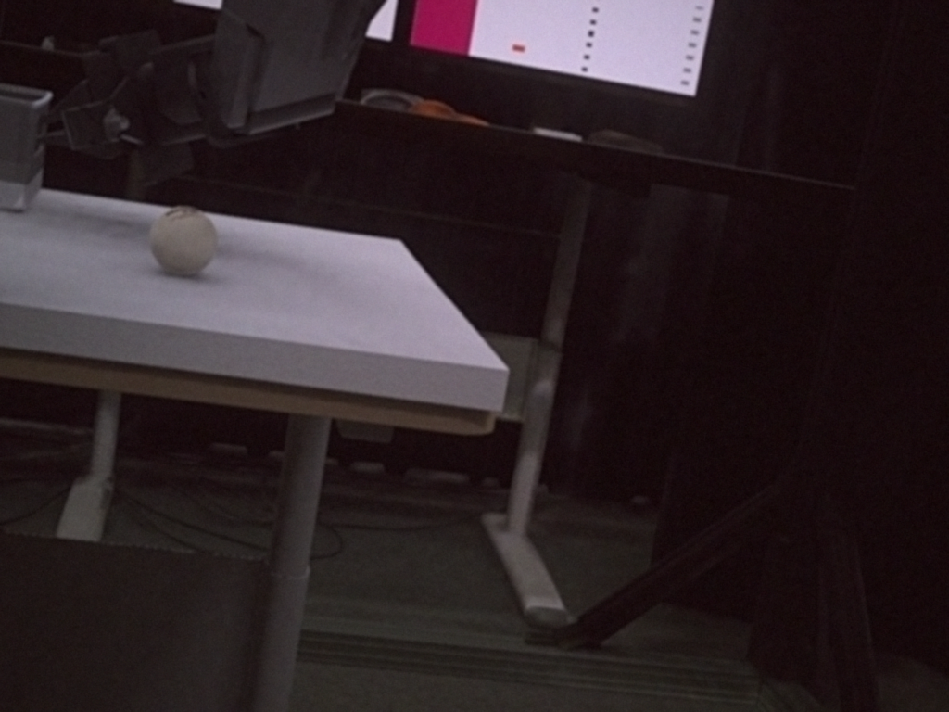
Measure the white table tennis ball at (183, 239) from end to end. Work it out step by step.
Real size ≈ 3.9 cm
Edges: (183, 206), (183, 274)
Size in the image = 274 - 206 = 68 px
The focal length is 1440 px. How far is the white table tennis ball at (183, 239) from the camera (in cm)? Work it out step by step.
Depth = focal length × real size / size in the image = 1440 × 3.9 / 68 = 82.6 cm
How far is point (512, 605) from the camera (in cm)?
234.0
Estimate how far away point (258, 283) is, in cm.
88.0
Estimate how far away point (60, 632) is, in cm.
121.1
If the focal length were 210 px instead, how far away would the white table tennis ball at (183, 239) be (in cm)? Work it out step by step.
Depth = focal length × real size / size in the image = 210 × 3.9 / 68 = 12.0 cm
